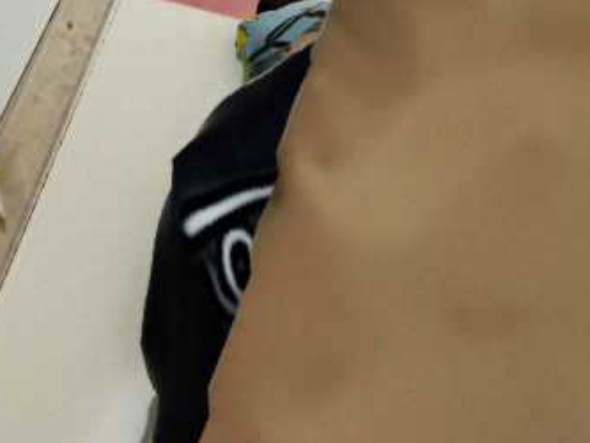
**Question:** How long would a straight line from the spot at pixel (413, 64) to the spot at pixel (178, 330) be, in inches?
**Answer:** 2.5 inches

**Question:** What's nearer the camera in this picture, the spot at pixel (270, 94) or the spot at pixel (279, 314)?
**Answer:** the spot at pixel (279, 314)

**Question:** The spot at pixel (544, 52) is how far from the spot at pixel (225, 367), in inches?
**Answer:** 2.3 inches

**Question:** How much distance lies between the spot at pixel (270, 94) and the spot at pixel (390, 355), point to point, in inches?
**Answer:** 2.4 inches

